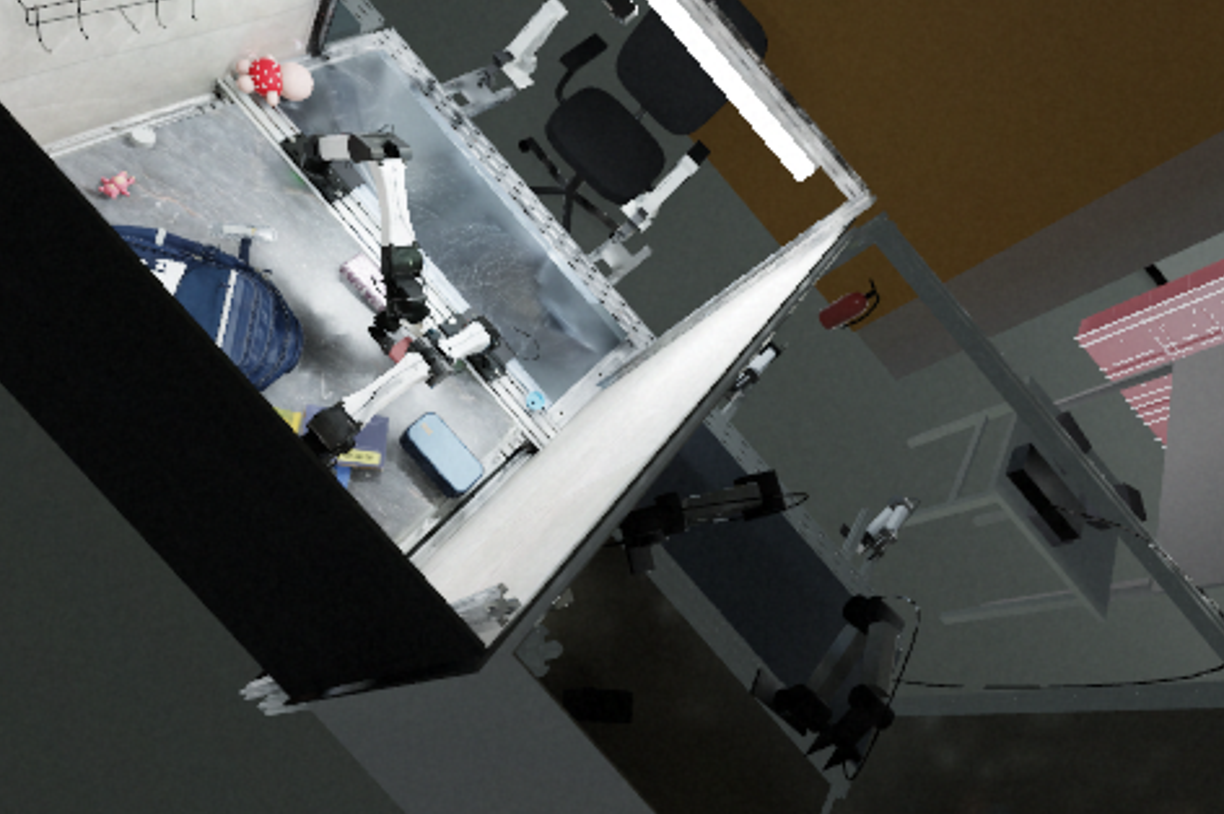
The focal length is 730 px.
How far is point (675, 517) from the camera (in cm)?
165.9
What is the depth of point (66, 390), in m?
1.134
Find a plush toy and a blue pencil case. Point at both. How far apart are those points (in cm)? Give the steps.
Plush toy: pixel (265, 71), depth ≈ 182.6 cm
Blue pencil case: pixel (465, 470), depth ≈ 169.9 cm
Difference in the image plane ≈ 111.1 cm
Depth difference = 182.6 - 169.9 = 12.7 cm
Total distance = √(difference in the image plane² + depth difference²) = √(111.1² + 12.7²) = 111.8 cm
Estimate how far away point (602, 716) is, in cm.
159.1
